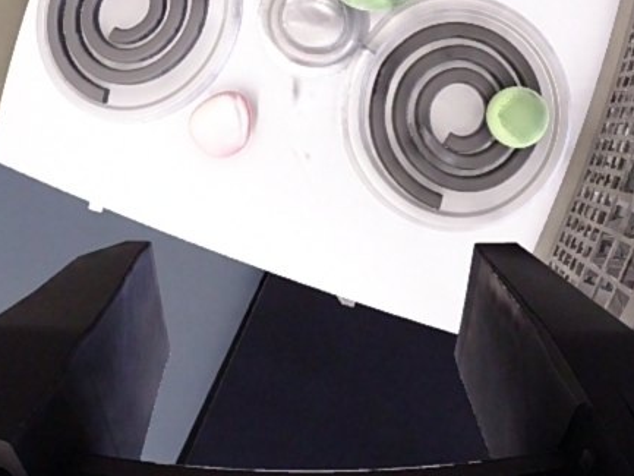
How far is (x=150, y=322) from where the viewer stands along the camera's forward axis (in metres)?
0.079

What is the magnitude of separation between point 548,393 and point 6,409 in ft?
0.190

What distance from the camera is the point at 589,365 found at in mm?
51

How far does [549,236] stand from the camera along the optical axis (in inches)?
10.52

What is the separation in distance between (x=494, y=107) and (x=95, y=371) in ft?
0.699

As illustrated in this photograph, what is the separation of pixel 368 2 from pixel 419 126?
0.226 feet

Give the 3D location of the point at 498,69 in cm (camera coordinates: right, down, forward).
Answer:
(9.4, -8.5, 24.2)

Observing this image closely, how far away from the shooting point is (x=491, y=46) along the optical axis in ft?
0.790

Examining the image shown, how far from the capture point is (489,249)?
7.9 centimetres

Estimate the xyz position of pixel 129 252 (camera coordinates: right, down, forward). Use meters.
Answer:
(-0.029, 0.003, 0.075)

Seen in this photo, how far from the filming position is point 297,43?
0.241 metres

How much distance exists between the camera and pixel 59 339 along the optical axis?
5.3cm

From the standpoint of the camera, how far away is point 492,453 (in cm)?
7.0

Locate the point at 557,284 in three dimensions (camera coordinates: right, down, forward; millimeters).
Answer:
(36, 8, 70)

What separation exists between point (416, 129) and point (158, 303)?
0.657 ft

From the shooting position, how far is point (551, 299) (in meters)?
0.065
